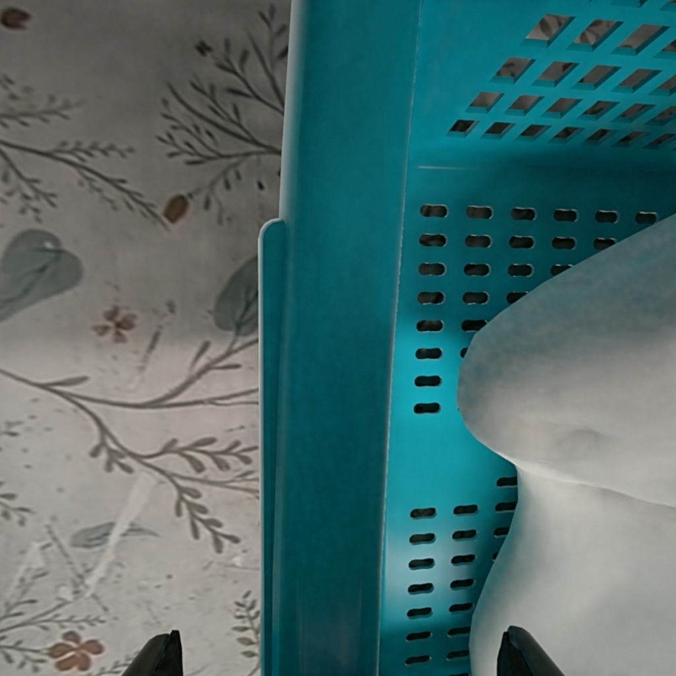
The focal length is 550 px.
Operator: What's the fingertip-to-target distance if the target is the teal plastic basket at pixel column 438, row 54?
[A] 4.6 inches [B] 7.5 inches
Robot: A
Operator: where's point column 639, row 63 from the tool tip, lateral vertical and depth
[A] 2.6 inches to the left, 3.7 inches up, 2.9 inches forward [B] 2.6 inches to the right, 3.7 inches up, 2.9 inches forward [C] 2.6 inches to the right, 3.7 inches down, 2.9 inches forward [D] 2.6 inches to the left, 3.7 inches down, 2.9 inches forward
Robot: B
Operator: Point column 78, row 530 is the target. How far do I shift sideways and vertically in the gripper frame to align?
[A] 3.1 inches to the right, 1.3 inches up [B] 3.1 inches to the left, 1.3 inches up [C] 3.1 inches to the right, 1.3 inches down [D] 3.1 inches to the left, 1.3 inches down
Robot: D
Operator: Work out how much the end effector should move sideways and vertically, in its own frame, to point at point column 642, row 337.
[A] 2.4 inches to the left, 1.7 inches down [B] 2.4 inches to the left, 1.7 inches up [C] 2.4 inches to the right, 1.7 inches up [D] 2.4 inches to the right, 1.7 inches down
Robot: C
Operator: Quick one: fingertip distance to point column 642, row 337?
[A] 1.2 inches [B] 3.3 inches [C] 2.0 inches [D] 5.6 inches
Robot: B
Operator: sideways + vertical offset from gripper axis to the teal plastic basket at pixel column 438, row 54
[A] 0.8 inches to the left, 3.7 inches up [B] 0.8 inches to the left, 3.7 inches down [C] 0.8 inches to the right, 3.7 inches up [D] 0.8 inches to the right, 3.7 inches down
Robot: C
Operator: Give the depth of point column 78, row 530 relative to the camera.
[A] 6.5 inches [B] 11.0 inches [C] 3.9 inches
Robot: A
